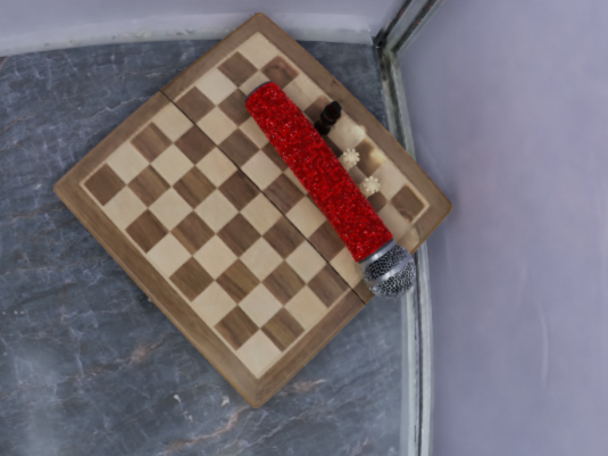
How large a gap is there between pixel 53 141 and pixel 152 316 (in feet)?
0.689

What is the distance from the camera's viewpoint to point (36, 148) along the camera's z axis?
438mm

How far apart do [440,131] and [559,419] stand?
0.316 meters

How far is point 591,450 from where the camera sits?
0.285 metres

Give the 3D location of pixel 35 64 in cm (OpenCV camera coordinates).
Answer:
(-28.5, -18.8, 45.0)

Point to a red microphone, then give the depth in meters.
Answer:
(398, 268), 0.418 meters

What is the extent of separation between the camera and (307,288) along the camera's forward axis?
44.9 cm

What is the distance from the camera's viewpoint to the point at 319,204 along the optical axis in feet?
1.434

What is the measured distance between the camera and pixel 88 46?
468 mm

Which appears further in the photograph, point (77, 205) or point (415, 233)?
point (415, 233)

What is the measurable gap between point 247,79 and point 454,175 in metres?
0.235

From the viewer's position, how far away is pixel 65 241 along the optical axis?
0.431 m

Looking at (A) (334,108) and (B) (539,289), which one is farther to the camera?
(A) (334,108)

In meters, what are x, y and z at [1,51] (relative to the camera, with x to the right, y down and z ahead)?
(-0.333, -0.212, 0.447)

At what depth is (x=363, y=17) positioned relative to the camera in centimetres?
54.1

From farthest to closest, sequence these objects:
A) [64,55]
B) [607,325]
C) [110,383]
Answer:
1. [64,55]
2. [110,383]
3. [607,325]

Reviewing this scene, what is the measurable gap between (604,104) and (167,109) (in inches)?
14.83

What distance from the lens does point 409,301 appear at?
20.63 inches
